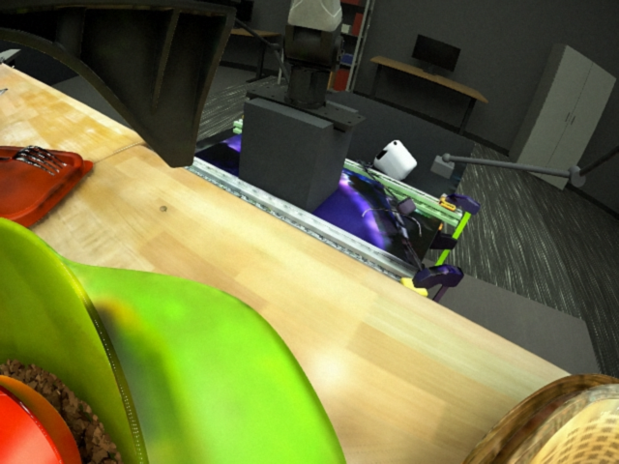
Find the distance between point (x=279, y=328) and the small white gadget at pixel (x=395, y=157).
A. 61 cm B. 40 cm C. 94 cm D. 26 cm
A.

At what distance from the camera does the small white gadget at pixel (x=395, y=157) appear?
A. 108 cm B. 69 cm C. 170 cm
B.

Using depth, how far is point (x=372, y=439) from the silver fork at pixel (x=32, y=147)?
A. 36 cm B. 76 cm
A.

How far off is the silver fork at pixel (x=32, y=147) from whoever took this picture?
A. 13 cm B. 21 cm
B.

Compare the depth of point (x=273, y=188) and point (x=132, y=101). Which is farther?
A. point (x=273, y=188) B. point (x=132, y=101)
A.

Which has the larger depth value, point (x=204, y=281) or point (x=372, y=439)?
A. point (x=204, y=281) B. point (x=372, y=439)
A.

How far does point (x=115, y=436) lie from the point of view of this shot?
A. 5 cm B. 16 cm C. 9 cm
C.

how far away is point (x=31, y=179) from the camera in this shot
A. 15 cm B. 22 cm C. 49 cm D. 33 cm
B.

